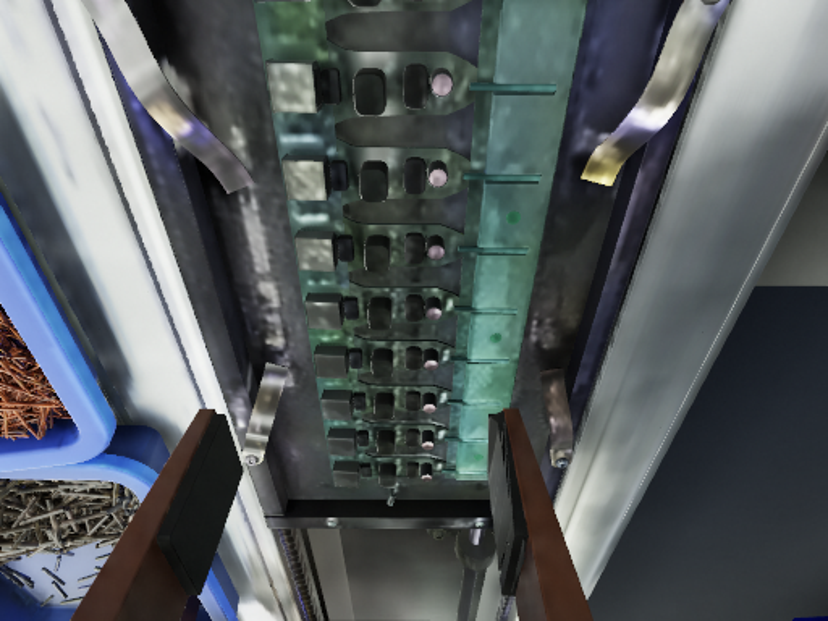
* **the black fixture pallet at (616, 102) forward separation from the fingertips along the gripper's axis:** 73 mm
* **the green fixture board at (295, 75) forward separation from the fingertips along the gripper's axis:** 63 mm
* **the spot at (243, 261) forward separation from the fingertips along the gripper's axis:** 75 mm
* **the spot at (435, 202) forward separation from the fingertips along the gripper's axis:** 74 mm
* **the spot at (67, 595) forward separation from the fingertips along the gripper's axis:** 76 mm
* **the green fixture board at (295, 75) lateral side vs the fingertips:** Left
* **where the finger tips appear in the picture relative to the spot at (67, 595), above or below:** Above
